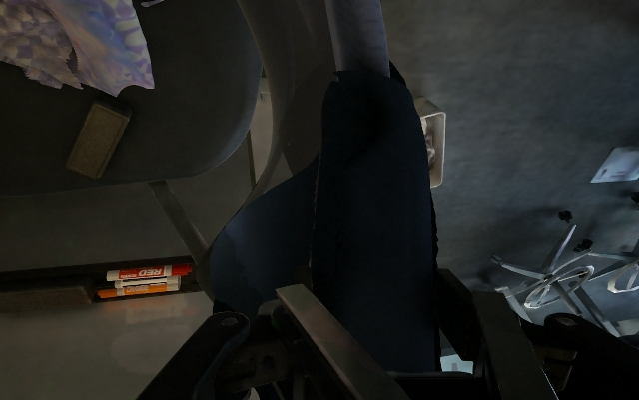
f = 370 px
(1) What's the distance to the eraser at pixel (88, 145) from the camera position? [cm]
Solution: 55.6 cm.
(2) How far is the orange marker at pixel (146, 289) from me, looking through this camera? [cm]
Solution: 60.8 cm.
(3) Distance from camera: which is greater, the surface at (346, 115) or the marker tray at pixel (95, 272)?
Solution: It's the marker tray at pixel (95, 272).
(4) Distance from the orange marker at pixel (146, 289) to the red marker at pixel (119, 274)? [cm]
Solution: About 5.4 cm, straight-line.
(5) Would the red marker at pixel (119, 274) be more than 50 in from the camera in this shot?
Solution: No.
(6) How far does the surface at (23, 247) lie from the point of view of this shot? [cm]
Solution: 67.9 cm.
